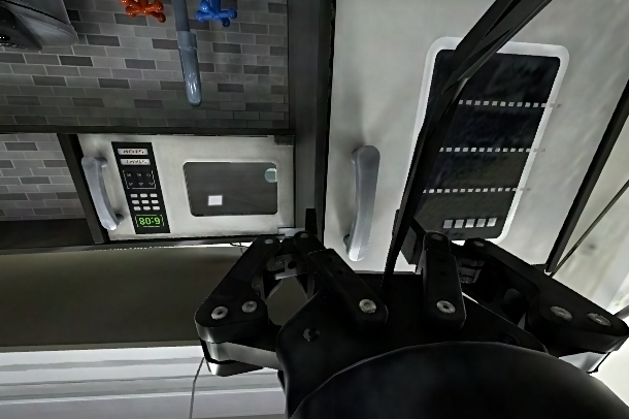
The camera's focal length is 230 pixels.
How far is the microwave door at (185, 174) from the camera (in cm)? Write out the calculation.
Physical size: about 15.0 cm
Edge pixels: (185, 135), (185, 237)
Apparent size = 237 - 135 = 102 px
Distance = focal length * physical size / apparent size = 230 * 15.0 / 102 = 33.8 cm
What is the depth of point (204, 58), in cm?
38.3
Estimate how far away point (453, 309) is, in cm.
7.4
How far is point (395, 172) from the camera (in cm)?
21.2
